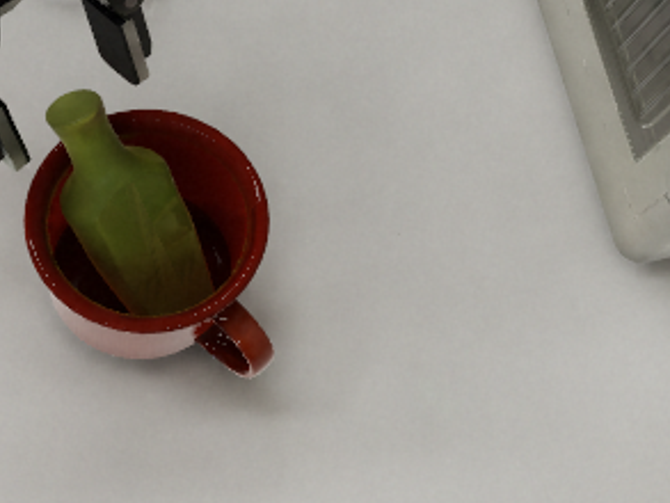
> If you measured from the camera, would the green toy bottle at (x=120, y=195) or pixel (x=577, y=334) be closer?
the green toy bottle at (x=120, y=195)
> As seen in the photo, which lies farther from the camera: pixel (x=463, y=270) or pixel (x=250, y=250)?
pixel (x=463, y=270)
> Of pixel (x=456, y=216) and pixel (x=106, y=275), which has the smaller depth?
pixel (x=106, y=275)
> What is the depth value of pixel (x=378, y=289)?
56.3 centimeters
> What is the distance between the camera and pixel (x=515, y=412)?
55.7 centimeters
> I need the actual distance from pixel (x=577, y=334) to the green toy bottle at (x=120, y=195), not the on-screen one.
23.7 centimeters
